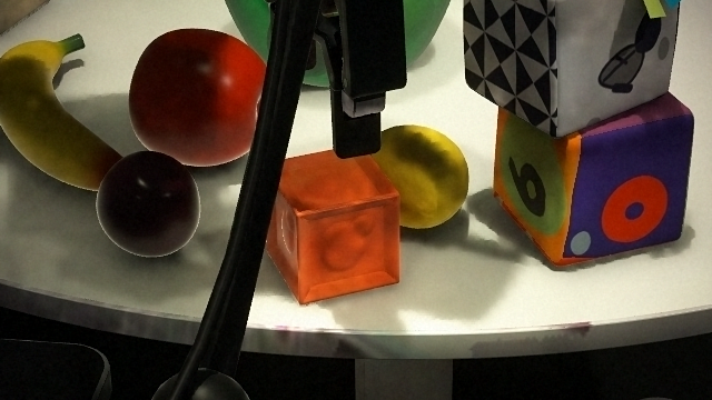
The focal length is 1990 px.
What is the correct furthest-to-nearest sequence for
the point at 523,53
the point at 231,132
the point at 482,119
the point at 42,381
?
the point at 482,119 > the point at 231,132 > the point at 523,53 > the point at 42,381

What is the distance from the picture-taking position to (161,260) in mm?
1027

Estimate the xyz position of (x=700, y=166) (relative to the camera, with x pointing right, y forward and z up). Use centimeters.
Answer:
(19.0, 110.3, 1.9)

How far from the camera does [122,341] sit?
225.2 cm

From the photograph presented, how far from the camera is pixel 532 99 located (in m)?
0.970

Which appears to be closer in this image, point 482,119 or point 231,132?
point 231,132

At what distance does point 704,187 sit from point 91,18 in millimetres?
418

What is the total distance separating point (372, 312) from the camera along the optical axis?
984 mm

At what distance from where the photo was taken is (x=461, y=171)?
1.025 metres

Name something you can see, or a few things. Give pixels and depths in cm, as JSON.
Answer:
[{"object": "dark purple plum", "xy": [137, 210], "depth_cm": 100.2}, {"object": "yellow banana", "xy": [37, 140], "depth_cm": 108.3}, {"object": "multicoloured block", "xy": [592, 183], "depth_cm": 98.7}]

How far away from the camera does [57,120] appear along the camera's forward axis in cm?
108.6

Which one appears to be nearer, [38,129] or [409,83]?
[38,129]

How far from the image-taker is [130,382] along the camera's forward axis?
2.184 metres

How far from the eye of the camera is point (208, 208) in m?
1.070

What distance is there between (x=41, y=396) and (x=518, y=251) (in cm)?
29.4

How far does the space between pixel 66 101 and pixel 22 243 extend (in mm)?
156

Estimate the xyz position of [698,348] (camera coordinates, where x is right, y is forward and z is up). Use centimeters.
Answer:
(38.1, 222.4, -16.6)

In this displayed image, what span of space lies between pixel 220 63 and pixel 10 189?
0.137m
